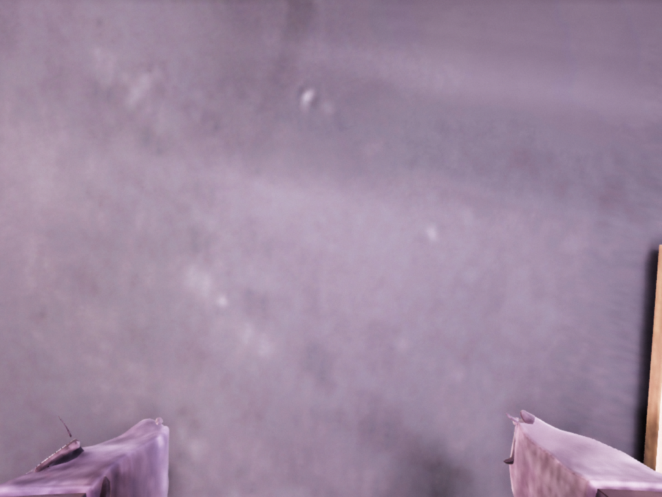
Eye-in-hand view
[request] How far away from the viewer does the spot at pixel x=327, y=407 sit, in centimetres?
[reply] The depth is 13.8 centimetres.
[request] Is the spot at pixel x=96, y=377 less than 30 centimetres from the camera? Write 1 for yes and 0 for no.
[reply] 1
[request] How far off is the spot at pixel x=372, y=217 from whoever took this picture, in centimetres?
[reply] Approximately 13.6 centimetres.
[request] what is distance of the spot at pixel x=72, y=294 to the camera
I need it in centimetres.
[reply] Looks like 13.7 centimetres.
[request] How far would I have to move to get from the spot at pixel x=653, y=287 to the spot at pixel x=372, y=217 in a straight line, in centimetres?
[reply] approx 6.0 centimetres
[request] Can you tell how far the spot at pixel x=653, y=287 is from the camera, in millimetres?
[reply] It's 138 millimetres away.
